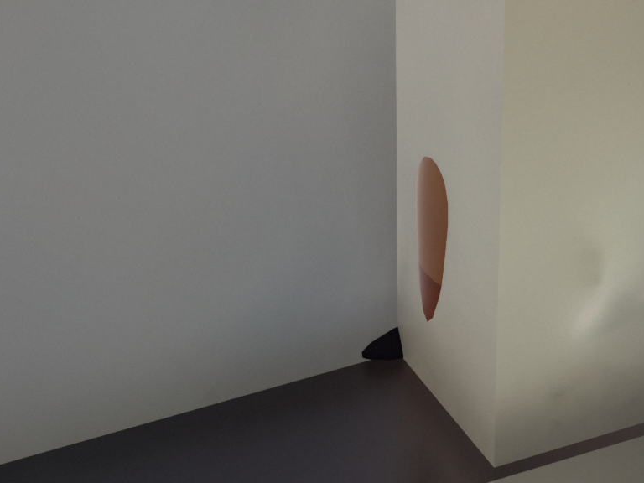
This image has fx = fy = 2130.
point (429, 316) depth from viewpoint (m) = 2.02
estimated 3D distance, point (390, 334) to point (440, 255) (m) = 0.17
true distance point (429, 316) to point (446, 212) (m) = 0.14
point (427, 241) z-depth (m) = 1.97
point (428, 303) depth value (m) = 2.01
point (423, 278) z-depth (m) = 2.00
